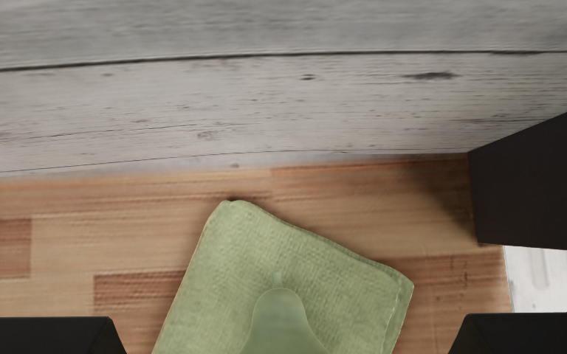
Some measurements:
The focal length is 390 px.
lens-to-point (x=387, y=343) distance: 18.3 centimeters.
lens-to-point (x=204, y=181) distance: 19.8 centimeters.
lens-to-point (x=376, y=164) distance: 20.0 centimeters.
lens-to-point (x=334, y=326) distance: 18.1 centimeters.
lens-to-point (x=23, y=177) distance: 19.8 centimeters.
